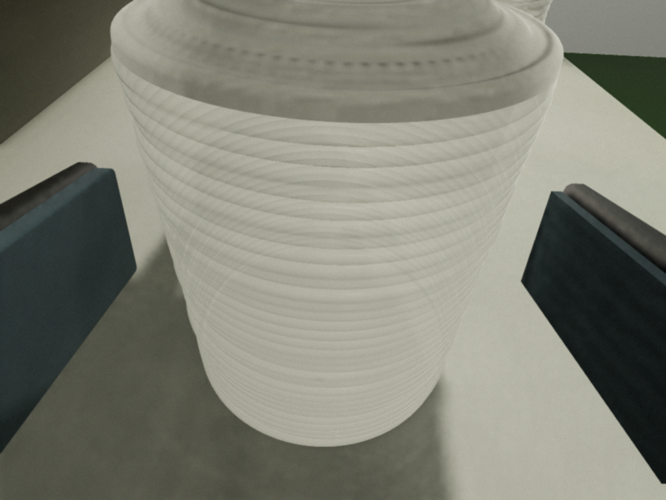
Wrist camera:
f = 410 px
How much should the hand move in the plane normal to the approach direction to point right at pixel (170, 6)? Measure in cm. 3.2 to the left and 3.7 up
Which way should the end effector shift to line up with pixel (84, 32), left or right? left
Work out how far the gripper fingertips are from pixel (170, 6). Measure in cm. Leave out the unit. 5.4
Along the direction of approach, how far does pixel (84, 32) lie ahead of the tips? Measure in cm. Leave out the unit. 32.8
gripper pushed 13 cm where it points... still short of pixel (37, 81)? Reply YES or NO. YES
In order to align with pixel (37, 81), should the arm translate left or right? left
